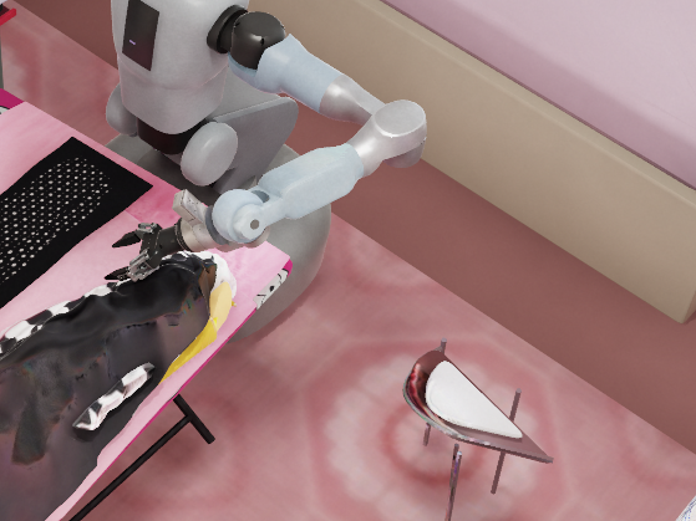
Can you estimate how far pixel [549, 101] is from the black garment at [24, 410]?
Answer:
1.59 m
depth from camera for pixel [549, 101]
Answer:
4.09 m
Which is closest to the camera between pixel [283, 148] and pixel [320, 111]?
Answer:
pixel [320, 111]
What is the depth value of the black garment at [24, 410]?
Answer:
3.09 m
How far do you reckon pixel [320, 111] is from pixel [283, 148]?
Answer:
0.83 m
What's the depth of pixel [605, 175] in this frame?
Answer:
4.06 m
